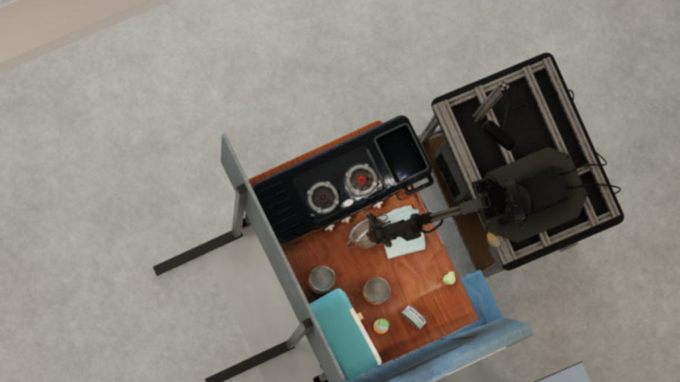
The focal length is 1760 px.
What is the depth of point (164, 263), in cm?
526.1
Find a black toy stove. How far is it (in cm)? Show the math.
Pixel: (360, 185)
Edges: (328, 149), (358, 211)
Size in the image = √((358 − 328)² + (211 − 149)²) = 69 px
Real size ≈ 18.1 cm
Distance from the camera = focal length × real size ÷ size in the image = 1760 × 18.1 ÷ 69 = 461.7 cm
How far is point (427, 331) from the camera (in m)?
4.607
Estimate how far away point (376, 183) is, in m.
4.589
